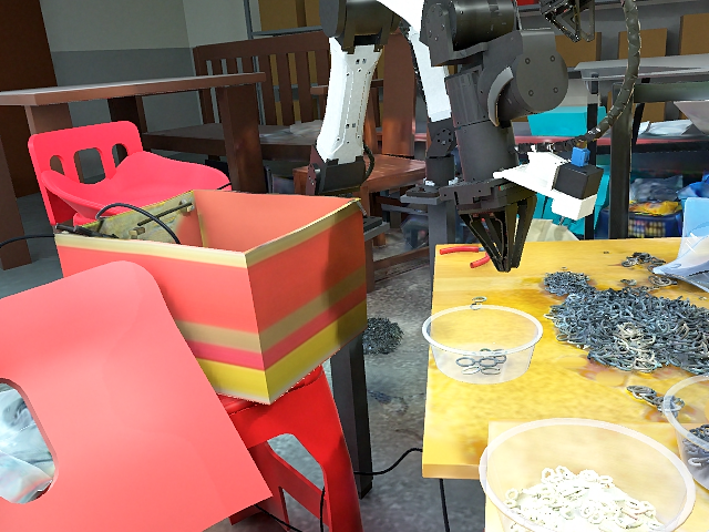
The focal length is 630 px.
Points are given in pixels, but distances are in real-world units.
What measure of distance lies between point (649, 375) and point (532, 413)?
0.446 ft

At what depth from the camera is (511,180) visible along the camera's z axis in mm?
606

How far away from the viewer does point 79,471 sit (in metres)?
0.589

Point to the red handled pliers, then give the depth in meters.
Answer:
(479, 263), 0.926 meters

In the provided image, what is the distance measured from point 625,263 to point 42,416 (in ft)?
2.453

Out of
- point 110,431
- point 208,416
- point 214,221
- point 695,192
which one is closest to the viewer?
point 110,431

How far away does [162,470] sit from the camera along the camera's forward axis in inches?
24.82

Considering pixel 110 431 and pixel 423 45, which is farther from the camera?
pixel 423 45

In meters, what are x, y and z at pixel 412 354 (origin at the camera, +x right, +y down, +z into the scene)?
(0.162, 0.245, 1.766)

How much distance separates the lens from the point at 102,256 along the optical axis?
2.380 feet

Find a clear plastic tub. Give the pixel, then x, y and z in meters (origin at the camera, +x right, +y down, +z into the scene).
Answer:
(458, 331), at (0.112, 0.071, 0.686)

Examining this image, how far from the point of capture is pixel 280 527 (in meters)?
1.159

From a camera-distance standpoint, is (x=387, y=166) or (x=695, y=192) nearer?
(x=695, y=192)

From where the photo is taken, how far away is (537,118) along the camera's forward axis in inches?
87.13

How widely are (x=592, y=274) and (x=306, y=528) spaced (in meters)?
0.683

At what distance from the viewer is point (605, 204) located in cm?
216.2

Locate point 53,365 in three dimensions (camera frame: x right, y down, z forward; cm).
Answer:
(-28.9, 9.5, 61.0)

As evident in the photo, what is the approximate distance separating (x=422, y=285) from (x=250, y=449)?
4.067ft

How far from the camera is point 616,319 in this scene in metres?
0.670
